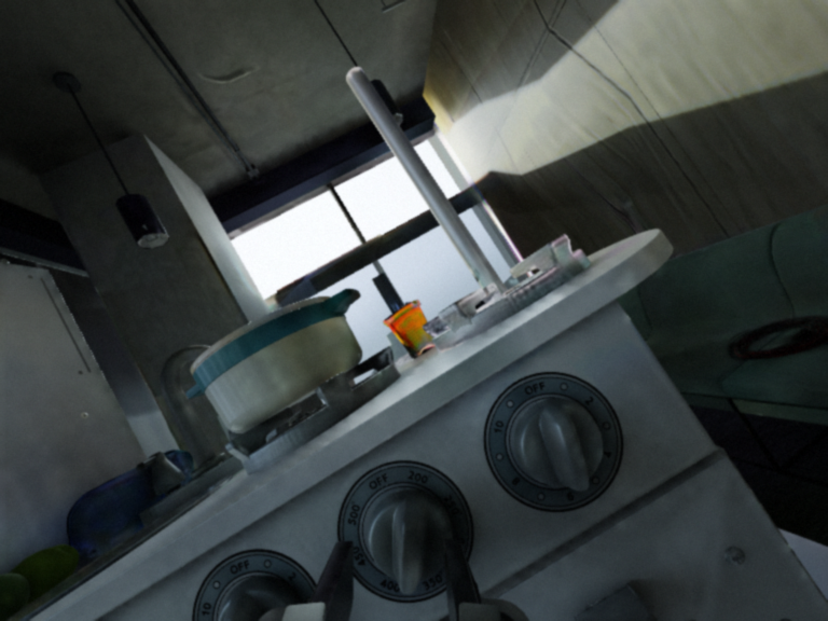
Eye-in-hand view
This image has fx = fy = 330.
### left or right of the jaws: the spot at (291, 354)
left

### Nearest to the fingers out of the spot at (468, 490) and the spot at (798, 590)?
the spot at (468, 490)

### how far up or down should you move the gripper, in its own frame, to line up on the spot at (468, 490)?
up 2.1 centimeters

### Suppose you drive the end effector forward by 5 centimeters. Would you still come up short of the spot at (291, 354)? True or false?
true

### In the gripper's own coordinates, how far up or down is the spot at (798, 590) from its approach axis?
down 1.5 centimeters

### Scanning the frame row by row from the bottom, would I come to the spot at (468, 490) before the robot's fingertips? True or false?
false

